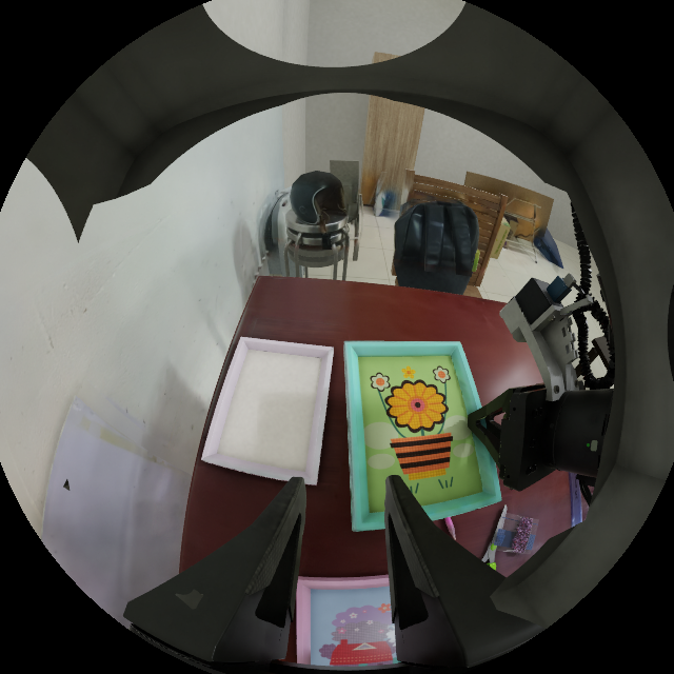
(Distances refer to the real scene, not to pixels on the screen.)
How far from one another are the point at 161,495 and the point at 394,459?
0.621 meters

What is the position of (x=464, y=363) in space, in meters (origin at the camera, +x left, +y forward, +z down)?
(-0.141, 0.247, 0.030)

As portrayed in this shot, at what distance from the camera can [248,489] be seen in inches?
9.14

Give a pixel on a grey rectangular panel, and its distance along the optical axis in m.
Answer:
[351, 199], 1.304 m

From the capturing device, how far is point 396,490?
74 millimetres

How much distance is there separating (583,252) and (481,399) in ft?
0.867

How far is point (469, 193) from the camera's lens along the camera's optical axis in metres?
0.738

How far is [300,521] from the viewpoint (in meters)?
0.074

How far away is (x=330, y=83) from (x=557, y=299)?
0.198m

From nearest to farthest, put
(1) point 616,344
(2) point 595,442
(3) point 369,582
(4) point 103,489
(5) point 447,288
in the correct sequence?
(1) point 616,344
(2) point 595,442
(3) point 369,582
(4) point 103,489
(5) point 447,288

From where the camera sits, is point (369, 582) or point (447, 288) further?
point (447, 288)

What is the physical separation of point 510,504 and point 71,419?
0.659m

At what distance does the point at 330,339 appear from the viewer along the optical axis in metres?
0.367

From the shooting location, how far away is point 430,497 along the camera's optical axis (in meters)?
0.171

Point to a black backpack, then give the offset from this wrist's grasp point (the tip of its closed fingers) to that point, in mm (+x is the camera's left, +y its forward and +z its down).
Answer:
(420, 245), offset (-278, 675, -367)

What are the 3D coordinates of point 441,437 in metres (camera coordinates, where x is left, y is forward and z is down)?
(-0.099, 0.206, 0.095)

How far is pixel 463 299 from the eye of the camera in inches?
17.40

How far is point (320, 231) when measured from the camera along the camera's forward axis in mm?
935

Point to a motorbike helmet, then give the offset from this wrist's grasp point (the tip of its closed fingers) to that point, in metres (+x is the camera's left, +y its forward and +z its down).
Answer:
(305,201), offset (0.128, 0.798, -0.603)

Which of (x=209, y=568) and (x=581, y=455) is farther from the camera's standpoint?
(x=581, y=455)
